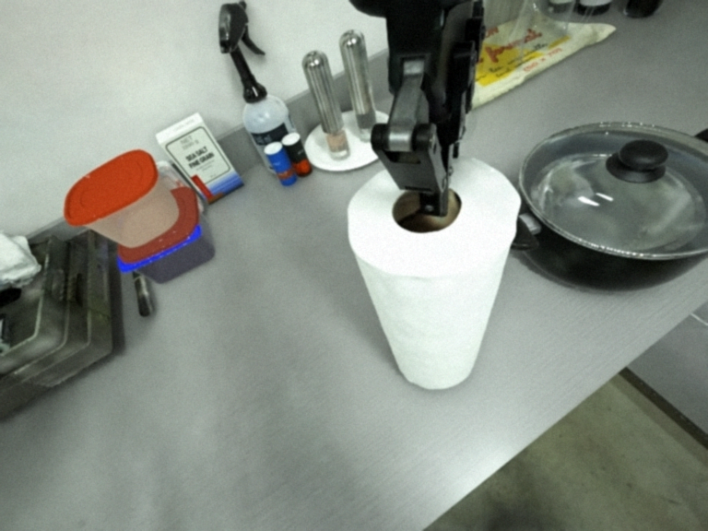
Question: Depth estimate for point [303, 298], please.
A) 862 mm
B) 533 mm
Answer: B) 533 mm

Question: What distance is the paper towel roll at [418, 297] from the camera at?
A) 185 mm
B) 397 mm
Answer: A) 185 mm

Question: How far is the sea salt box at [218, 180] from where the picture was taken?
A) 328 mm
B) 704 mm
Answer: B) 704 mm

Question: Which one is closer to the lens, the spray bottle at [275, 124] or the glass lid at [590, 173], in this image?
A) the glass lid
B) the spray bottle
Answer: A) the glass lid

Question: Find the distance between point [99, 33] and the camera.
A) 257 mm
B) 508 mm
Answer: B) 508 mm

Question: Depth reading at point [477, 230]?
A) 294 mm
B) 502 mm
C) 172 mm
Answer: C) 172 mm

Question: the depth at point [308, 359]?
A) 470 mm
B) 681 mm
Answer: A) 470 mm

